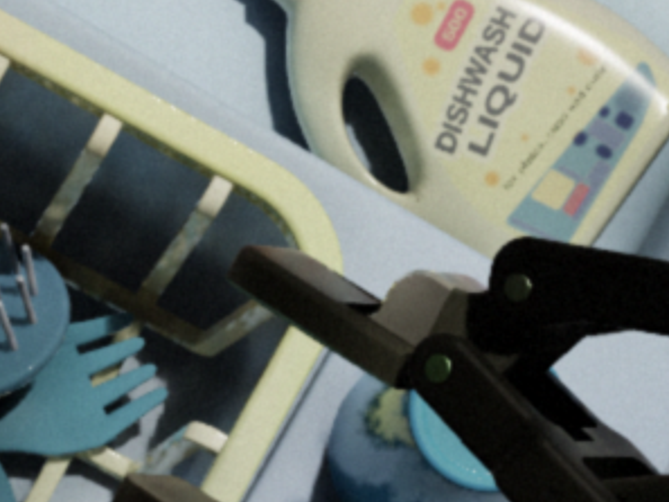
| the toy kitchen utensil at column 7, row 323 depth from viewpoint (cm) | 105.9 |
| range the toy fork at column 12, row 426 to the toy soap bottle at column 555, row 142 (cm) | 12.4 |
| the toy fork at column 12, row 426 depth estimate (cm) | 107.6 |
